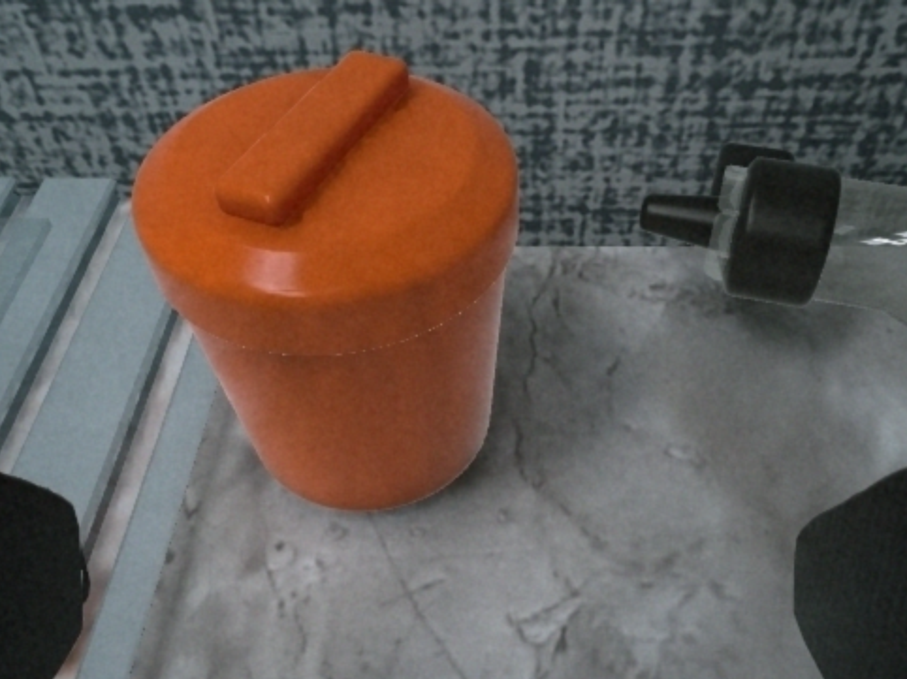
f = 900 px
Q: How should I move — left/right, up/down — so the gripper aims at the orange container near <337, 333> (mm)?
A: left 18 millimeters, then up 5 millimeters
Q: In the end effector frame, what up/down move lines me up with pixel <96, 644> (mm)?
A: down 59 millimeters
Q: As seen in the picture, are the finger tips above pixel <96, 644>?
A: yes
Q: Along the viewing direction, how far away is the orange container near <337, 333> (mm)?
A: roughly 138 millimeters
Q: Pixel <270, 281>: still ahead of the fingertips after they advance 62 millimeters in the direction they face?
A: no
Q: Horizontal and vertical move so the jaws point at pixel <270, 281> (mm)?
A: left 27 millimeters, then up 13 millimeters
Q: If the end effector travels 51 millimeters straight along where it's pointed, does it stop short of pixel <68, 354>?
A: yes
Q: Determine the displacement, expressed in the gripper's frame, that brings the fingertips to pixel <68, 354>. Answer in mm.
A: left 97 millimeters, then down 28 millimeters, then forward 116 millimeters
